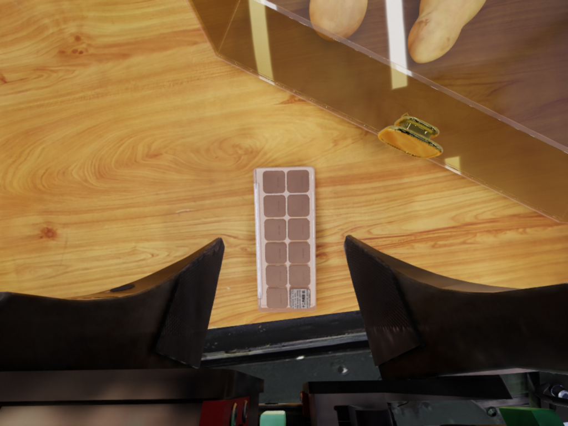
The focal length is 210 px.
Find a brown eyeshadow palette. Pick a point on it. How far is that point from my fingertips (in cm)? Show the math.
Where the fingertips would meet: pixel (283, 233), depth ≈ 14.4 cm
Brown eyeshadow palette: pixel (279, 201), depth ≈ 18.1 cm
Ahead = object depth − fingertip depth = 18.1 − 14.4 = 3.7 cm
Right of the fingertips ≈ -0.4 cm
Down from the fingertips ≈ -2.4 cm
Straight-line distance = √(ahead² + right² + down²) = √(3.7² + (-0.4)² + (-2.4)²) = 4.4 cm
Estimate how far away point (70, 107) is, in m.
0.189
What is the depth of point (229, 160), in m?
0.191
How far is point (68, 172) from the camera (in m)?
0.195
